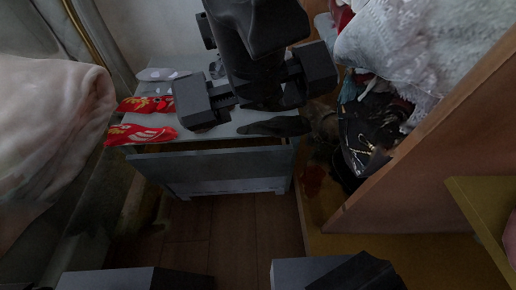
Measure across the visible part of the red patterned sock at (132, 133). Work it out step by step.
True size ~ 15.1 cm
Edge pixels: (107, 135), (174, 130)
Size in the image = sqrt((174 - 107)**2 + (135 - 130)**2) = 67 px
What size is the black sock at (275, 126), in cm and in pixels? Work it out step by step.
True size ~ 15.2 cm
Edge pixels: (242, 126), (311, 126)
Size in the image = 311 - 242 = 69 px
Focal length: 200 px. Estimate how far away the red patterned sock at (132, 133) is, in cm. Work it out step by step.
Depth = focal length * true size / size in the image = 200 * 15.1 / 67 = 45.1 cm
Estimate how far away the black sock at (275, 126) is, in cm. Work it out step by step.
Depth = focal length * true size / size in the image = 200 * 15.2 / 69 = 44.1 cm
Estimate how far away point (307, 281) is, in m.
0.284
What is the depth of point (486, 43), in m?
0.203
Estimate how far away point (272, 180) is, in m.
0.651
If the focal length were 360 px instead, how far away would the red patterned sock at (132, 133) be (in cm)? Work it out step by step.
Depth = focal length * true size / size in the image = 360 * 15.1 / 67 = 81.1 cm
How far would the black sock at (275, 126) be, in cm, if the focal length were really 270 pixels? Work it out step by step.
Depth = focal length * true size / size in the image = 270 * 15.2 / 69 = 59.5 cm
